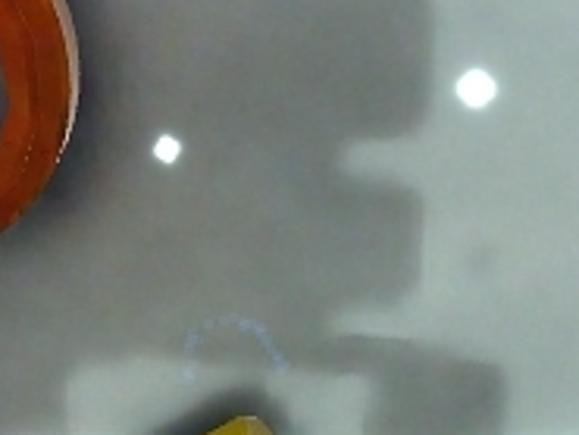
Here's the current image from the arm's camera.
Query: At what distance from the camera does pixel (158, 86) appear? (Unit: meters) A rough figure will do. Answer in JSON.
Result: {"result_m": 0.09}
Query: what depth is pixel (464, 51) at
(Unit: meters) A rough figure will do. Answer in JSON.
Result: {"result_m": 0.09}
Query: Pixel (220, 314) or pixel (35, 164), farther from camera? Answer in JSON.
Result: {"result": "pixel (220, 314)"}
Query: Camera-to-pixel (511, 123) range? (Unit: meters) A rough figure will do. Answer in JSON.
Result: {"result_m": 0.10}
Query: Estimate the camera's range to pixel (380, 311). (Unit: meters) A rough figure will do. Answer in JSON.
Result: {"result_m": 0.11}
Query: What is the direct line distance between pixel (305, 392) and pixel (158, 86)? (Unit: meters) A rough figure will do. Answer in JSON.
Result: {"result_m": 0.05}
Query: In three-dimensional space, how far apart are pixel (35, 164) and pixel (464, 51)? (Unit: meters) A rough figure will do. Answer in JSON.
Result: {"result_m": 0.05}
